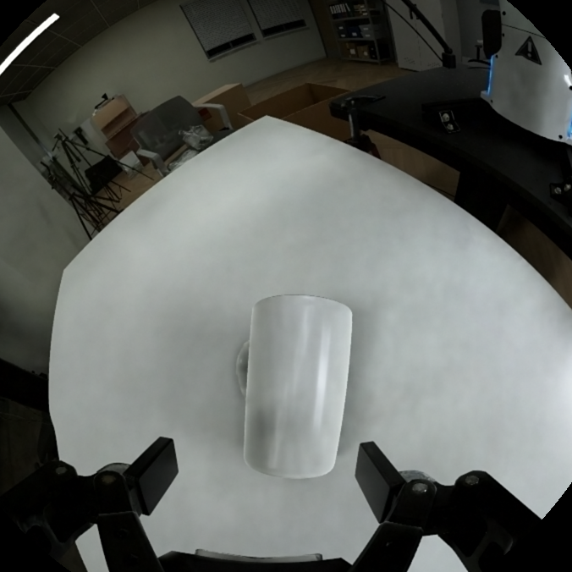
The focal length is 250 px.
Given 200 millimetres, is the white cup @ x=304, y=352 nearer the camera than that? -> Yes.
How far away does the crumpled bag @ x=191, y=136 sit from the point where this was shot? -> 1256 millimetres.
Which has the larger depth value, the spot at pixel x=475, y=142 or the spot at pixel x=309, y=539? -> The spot at pixel x=475, y=142.
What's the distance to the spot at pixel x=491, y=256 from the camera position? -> 214 millimetres.
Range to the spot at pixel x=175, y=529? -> 161 millimetres.
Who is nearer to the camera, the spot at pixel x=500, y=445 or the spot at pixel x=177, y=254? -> The spot at pixel x=500, y=445.
